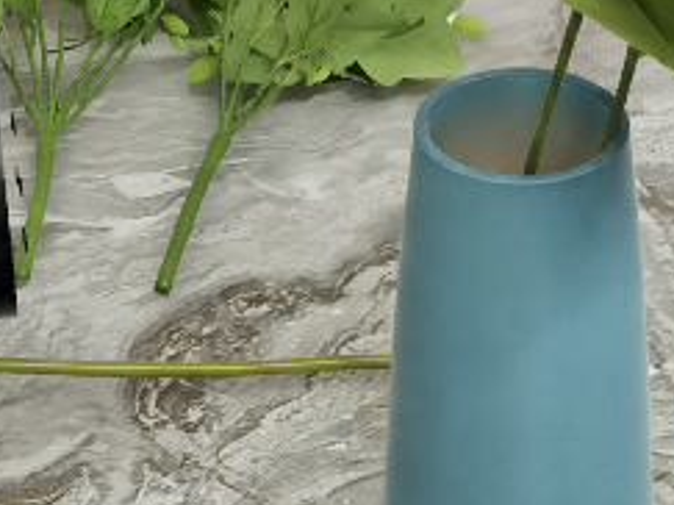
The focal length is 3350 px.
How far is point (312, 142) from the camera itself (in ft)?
4.775

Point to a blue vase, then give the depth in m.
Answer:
[472,417], 1.077 m

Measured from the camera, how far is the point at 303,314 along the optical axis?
4.429 ft

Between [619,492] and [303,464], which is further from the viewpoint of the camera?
[303,464]

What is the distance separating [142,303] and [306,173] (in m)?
0.115

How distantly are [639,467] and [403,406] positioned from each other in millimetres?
82

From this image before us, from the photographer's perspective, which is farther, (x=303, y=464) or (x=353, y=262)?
(x=353, y=262)

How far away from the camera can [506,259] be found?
1.045 m

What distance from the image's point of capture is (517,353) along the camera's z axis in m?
1.061

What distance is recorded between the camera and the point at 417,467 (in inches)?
43.44

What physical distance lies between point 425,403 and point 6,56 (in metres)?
0.487

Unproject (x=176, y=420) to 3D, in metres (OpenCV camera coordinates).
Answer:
(-0.062, 0.065, 1.294)

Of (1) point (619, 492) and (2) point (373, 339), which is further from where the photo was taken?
(2) point (373, 339)

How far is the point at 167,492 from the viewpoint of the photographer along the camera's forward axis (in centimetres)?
125.7

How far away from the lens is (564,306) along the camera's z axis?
3.461ft

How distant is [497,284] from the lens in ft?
3.446

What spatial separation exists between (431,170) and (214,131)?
425 millimetres

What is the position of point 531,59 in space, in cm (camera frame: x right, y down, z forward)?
(8.7, -8.7, 150.8)
